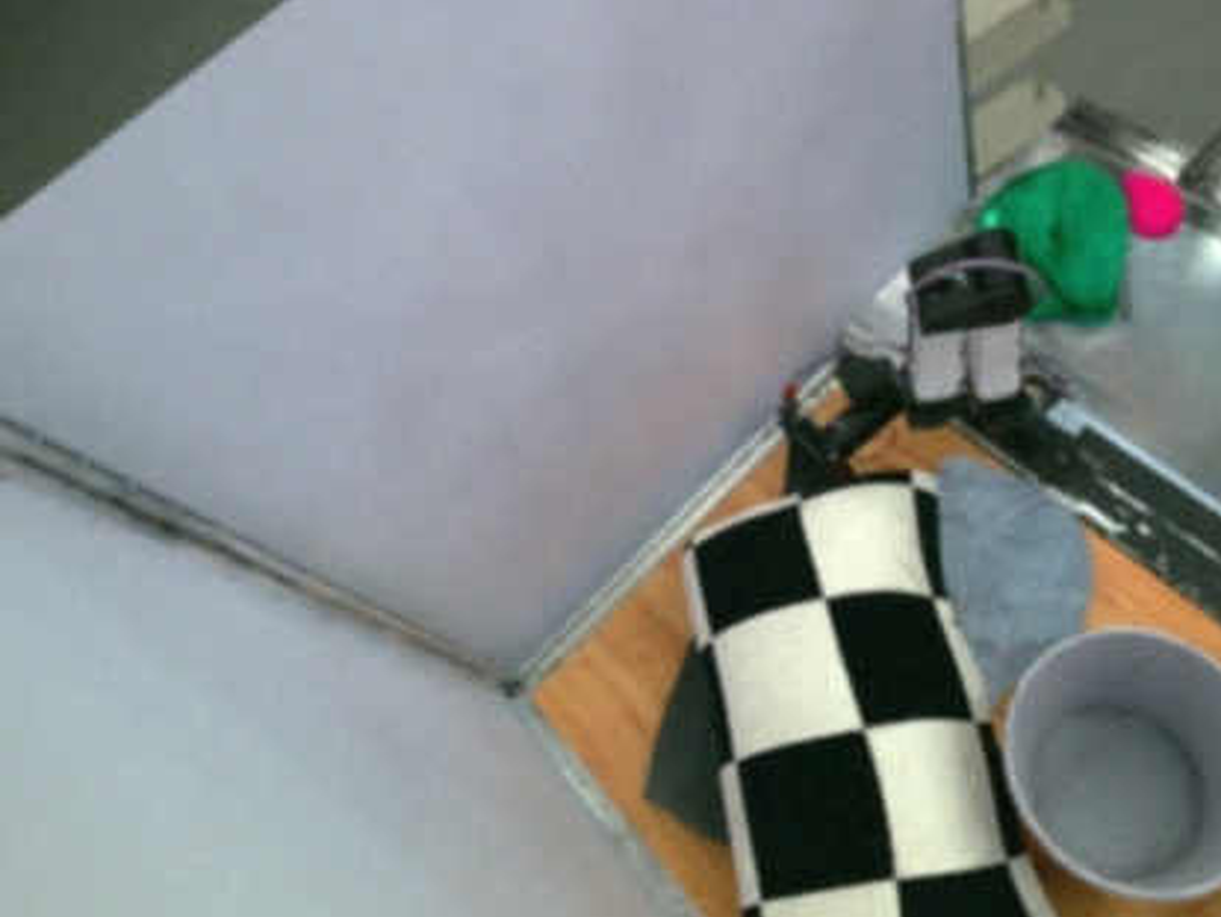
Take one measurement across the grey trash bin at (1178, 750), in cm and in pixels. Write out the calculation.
True size ≈ 24.8 cm
Edge pixels: (1141, 628), (1141, 902)
Size in pixels = 902 - 628 = 274 px
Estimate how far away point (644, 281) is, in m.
1.14
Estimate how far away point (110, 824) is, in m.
0.51
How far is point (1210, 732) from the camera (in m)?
1.03
